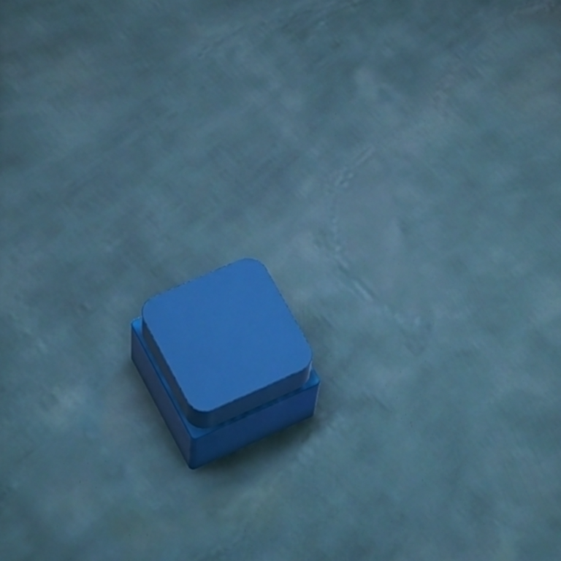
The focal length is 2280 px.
More than 200 cm between the camera and pixel (217, 447)?
Answer: No
Estimate the distance that separates the blue block at (245, 335) and pixel (202, 425). Report lengths in centimeters. Tell me briefly.
Answer: 4.3 cm or so.
How far off is the blue block at (245, 335) from whoever took this picture in centimeters? Tell me briefly.
Answer: 97.7 cm or so.
Between pixel (257, 339) and pixel (218, 350), how far is it in centimeters? Tell me briefly.
Answer: Close to 1.8 cm.
